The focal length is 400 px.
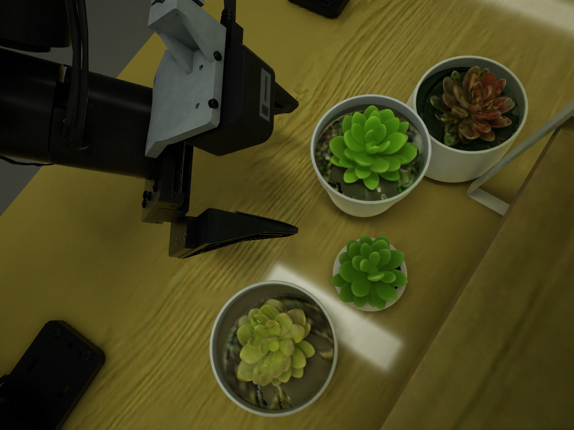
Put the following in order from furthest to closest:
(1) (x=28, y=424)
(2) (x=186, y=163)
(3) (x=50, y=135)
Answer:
1. (1) (x=28, y=424)
2. (2) (x=186, y=163)
3. (3) (x=50, y=135)

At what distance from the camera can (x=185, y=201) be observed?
23.9cm

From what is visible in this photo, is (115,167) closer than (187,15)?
No

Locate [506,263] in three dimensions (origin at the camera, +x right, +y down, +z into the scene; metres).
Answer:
(0.116, 0.026, 0.209)

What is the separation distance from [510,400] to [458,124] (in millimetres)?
224

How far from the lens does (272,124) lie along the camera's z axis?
18.8 centimetres

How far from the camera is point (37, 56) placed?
142.5 centimetres

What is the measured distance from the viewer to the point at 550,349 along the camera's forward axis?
0.196 metres

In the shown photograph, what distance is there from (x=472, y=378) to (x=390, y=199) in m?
0.135

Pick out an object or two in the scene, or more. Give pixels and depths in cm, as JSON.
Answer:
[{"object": "small green succulent", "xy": [354, 277], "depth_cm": 32.0}, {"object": "pale green succulent", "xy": [279, 351], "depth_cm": 27.2}, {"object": "bright green succulent", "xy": [378, 171], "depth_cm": 28.2}]

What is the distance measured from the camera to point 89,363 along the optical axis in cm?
36.9

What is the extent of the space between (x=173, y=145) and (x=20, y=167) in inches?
54.11

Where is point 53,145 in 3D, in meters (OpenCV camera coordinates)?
(-0.124, -0.037, 0.211)

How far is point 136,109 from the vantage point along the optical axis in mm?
222

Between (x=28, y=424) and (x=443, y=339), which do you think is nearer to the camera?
(x=443, y=339)

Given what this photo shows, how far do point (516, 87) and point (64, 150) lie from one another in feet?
1.113

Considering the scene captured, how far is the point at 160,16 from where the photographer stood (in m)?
0.168

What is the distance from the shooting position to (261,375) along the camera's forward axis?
0.260m
